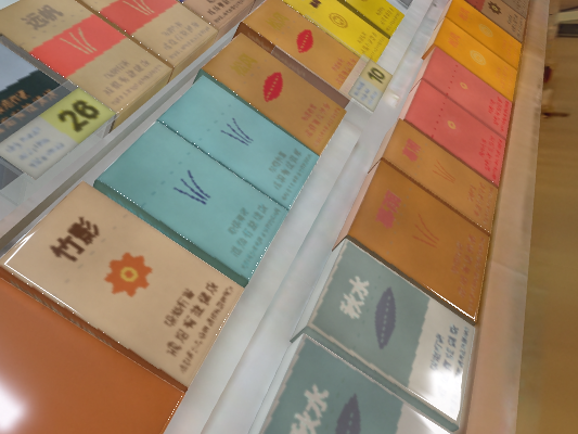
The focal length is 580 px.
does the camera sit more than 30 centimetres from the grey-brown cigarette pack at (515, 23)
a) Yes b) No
a
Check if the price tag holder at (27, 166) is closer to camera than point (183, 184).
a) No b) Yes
b
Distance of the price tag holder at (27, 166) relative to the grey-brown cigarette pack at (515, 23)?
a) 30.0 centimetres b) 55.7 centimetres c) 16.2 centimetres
b
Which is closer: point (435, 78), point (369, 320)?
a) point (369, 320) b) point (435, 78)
a
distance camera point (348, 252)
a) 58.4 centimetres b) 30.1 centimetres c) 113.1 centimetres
b
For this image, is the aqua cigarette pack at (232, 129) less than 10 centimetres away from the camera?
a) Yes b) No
b
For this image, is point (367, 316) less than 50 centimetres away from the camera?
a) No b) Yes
b
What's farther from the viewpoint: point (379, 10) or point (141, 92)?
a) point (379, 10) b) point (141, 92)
a
